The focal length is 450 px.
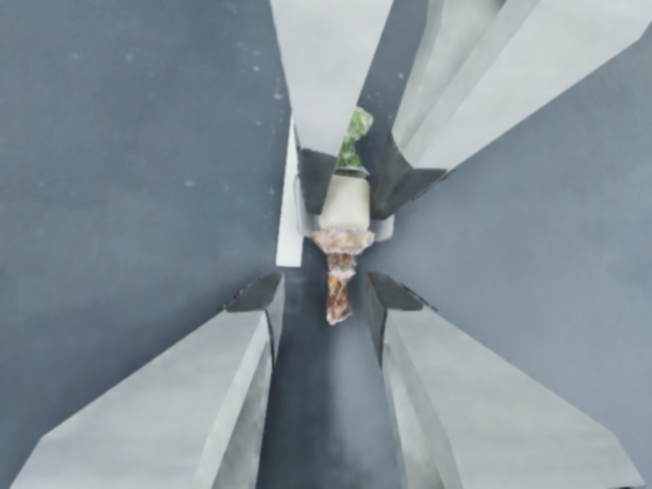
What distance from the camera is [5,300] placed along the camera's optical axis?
5.04 inches

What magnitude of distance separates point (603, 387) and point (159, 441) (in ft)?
0.562

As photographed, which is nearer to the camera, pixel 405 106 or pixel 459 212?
pixel 405 106

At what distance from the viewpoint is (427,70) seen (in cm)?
12.1

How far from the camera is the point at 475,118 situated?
105 mm

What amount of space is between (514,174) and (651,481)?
12.6cm

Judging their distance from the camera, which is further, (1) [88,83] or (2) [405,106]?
(1) [88,83]

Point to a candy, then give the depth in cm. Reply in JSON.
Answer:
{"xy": [337, 299], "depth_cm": 13.5}

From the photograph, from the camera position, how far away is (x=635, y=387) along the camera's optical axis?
176 mm

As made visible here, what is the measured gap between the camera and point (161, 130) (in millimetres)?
154

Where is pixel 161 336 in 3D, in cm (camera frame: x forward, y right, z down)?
(13.6, -5.0, 2.8)

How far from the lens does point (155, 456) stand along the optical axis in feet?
0.204

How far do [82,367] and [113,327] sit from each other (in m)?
0.013

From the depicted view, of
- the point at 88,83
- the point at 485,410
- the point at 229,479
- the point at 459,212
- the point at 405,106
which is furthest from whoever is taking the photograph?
the point at 459,212

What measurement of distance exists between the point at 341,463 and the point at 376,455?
0.46 inches

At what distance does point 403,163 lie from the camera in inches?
4.91

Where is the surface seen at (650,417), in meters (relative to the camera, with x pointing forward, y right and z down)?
(0.174, 0.125, 0.067)

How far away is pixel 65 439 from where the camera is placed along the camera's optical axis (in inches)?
2.55
